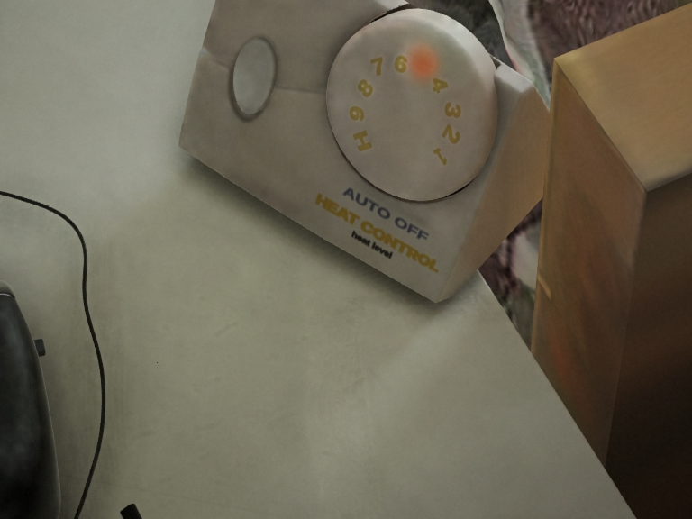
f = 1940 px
From the camera, how far is the spot at x=190, y=514? Answer in metres. -> ~0.569 m.
Determine whether the spot at x=494, y=268 or the spot at x=47, y=222 is closer to the camera. -> The spot at x=47, y=222.
please estimate depth for the spot at x=338, y=232
Answer in metres. -> ~0.604 m.
I need to know if the spot at x=391, y=21 is closer than 0.3 m to the camera. Yes or no? -> No.
